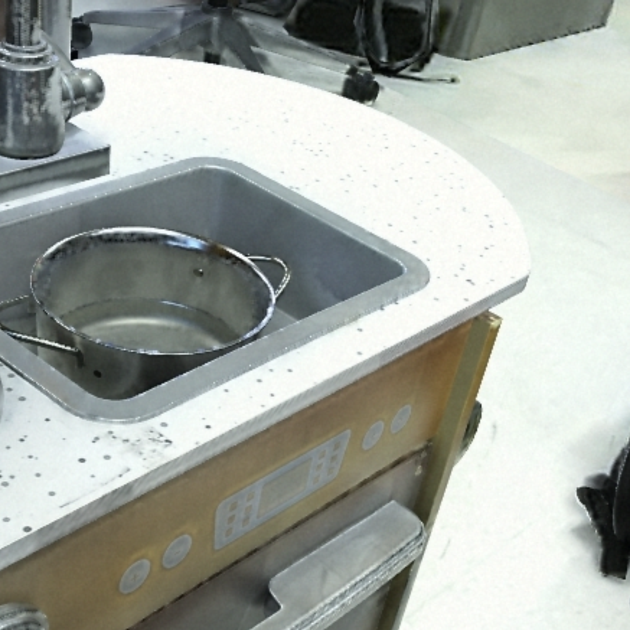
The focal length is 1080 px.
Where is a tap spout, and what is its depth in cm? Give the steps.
Pixel: (20, 23)
Opposite edges: (4, 23), (40, 23)
Size in the image = 40 - 4 = 36 px
Actual size: about 1.9 cm
Depth = focal length * actual size / size in the image = 1080 * 1.9 / 36 = 57.0 cm
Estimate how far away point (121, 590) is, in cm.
47.9
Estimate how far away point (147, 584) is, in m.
0.49
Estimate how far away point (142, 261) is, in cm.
62.4
